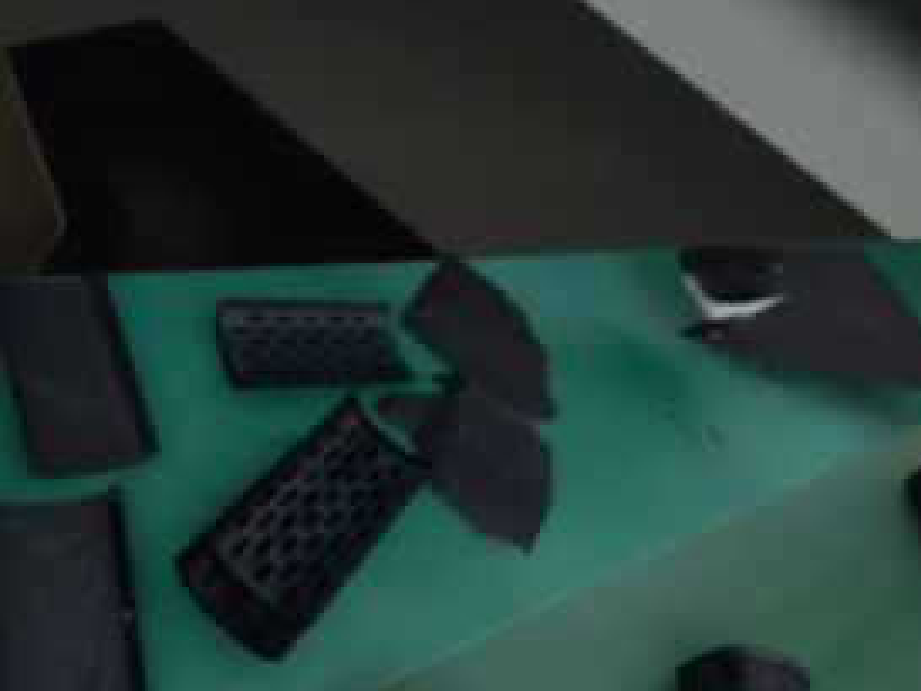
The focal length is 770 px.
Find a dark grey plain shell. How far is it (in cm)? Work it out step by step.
Position in the image: (96, 392)
Edges: (10, 377), (131, 351)
Apparent span = sqrt((131 - 10)^2 + (377 - 351)^2) = 124 px
Real span ≈ 9.0 cm
Distance from the camera = focal length * real span / apparent span = 770 * 9.0 / 124 = 55.9 cm
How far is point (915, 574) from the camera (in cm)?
95.5
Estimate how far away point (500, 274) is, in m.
0.966
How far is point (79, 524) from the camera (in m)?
0.520
